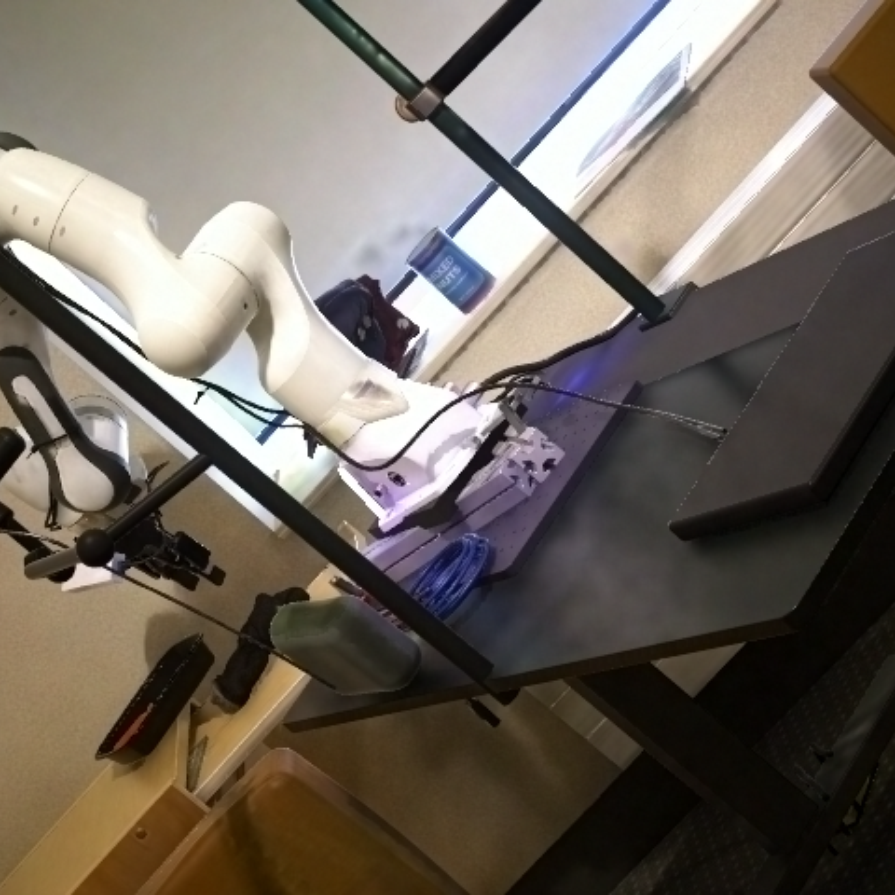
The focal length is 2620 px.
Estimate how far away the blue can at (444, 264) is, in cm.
386.8
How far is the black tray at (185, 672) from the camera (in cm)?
372.8
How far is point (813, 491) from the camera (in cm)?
223.4
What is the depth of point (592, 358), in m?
3.228
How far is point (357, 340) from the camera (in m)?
3.842
